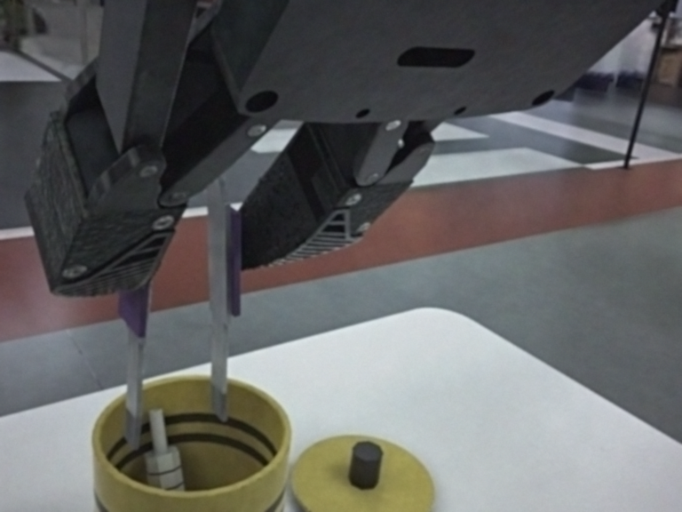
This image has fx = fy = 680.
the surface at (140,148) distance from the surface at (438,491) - 35.6 centimetres
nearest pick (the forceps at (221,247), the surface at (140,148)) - the surface at (140,148)
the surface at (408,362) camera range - 57.1 centimetres
